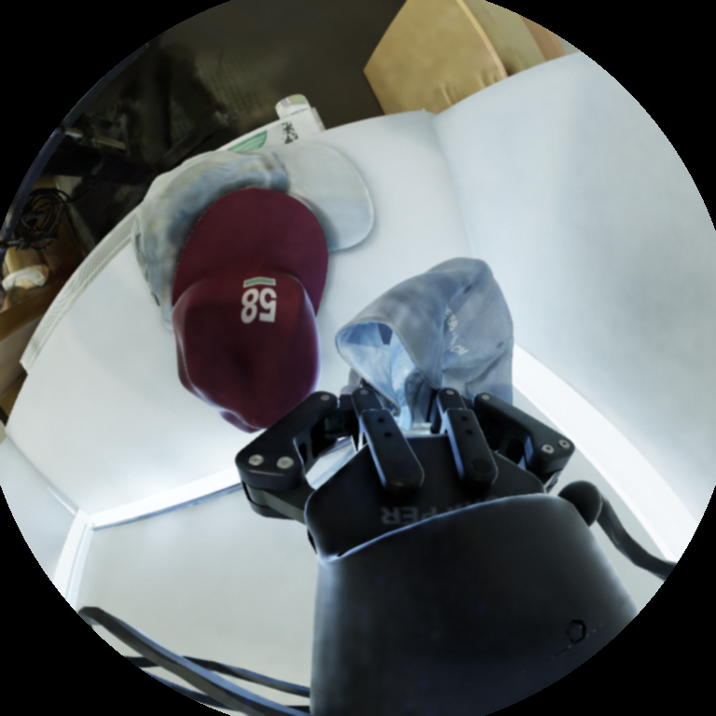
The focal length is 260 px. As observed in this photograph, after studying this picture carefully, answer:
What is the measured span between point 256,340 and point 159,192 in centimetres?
18.1

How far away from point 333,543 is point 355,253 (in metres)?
0.29

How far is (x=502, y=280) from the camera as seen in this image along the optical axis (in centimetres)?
28.3

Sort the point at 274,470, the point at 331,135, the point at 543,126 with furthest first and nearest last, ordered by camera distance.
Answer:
the point at 331,135 > the point at 543,126 > the point at 274,470

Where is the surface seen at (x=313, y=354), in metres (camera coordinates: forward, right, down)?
(0.244, -0.042, -0.003)

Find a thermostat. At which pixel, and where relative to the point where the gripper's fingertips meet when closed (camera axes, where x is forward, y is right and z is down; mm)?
(300,105), offset (121, -121, -447)

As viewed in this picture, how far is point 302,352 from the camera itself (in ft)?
0.78

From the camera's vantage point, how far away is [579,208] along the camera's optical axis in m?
0.13

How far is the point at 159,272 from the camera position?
0.21 metres

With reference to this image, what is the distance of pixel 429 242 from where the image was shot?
302 millimetres

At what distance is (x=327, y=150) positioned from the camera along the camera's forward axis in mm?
219

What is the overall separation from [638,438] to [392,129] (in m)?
0.42

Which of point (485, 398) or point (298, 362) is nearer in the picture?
point (485, 398)

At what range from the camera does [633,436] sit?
0.14 m

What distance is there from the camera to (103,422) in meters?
0.30

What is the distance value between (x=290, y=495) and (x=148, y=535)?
602mm

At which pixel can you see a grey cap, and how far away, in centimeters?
(184,191), 17.0 centimeters

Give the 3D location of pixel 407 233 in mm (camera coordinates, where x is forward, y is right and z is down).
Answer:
(291, 61, -152)

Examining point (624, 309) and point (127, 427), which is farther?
point (127, 427)

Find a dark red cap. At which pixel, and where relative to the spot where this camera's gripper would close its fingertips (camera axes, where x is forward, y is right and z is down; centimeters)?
(251, 327), offset (5.4, -12.1, -4.1)
